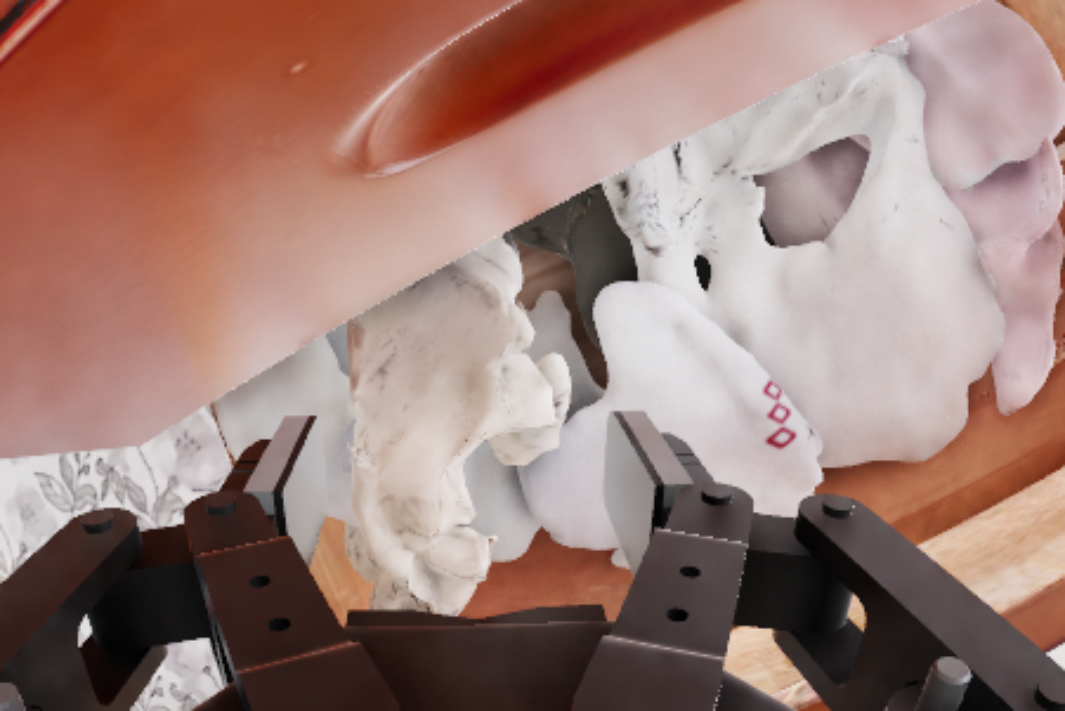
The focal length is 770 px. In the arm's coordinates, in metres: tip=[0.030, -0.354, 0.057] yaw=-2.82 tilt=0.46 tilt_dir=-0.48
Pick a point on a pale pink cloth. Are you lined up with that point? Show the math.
Pale pink cloth: pixel (988, 90)
Going straight down, the gripper lands at: (548, 434)
Gap right in the picture ≈ 0.158 m
Gap up in the picture ≈ 0.118 m
Picture right, in the arm's axes = (cos(yaw), sin(yaw)) = (cos(-2.82), sin(-2.82)) = (-0.949, -0.316)
Picture up, in the arm's axes = (-sin(yaw), cos(yaw)) = (0.316, -0.949)
Move = gap right × picture right + gap up × picture up = 0.158 × (-0.949, -0.316) + 0.118 × (0.316, -0.949) = (-0.113, -0.162) m
Target = tip + move = (0.030, -0.354) + (-0.113, -0.162) = (-0.083, -0.516) m
Length of the move = √((-0.113)² + (-0.162)²) = 0.198 m
Lined up (within 0.02 m)? 0.198 ≥ 0.02, so no
